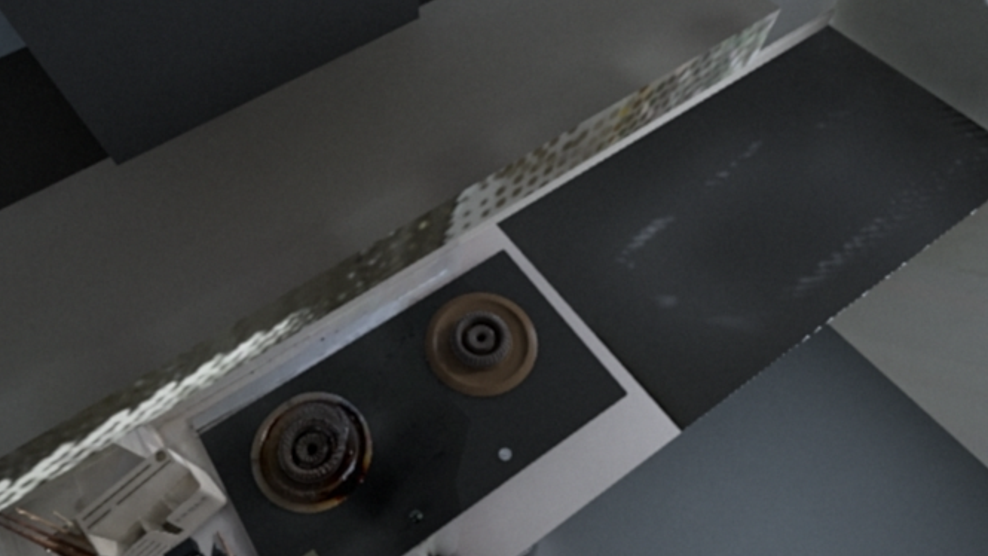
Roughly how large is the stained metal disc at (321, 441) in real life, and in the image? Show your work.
True span ≈ 22.3 cm
Endpoints: (267, 496), (354, 409)
Span in pixels = √((354 - 267)² + (496 - 409)²) = 123 px
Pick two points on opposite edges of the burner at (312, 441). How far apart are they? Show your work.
True span ≈ 11.8 cm
Endpoints: (312, 417), (312, 482)
Span in pixels = 482 - 417 = 65 px
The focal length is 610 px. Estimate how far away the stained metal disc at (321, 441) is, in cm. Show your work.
Depth = focal length × true span / span in pixels = 610 × 22.3 / 123 = 110.6 cm
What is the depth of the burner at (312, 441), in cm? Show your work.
Depth = focal length × true span / span in pixels = 610 × 11.8 / 65 = 110.7 cm
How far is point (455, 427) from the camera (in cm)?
116.0
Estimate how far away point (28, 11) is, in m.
0.383
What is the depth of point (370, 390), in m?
1.197
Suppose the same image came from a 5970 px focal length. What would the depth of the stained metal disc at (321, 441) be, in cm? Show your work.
Depth = focal length × true span / span in pixels = 5970 × 22.3 / 123 = 1082.4 cm
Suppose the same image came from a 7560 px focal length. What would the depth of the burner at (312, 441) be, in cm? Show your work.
Depth = focal length × true span / span in pixels = 7560 × 11.8 / 65 = 1372.4 cm
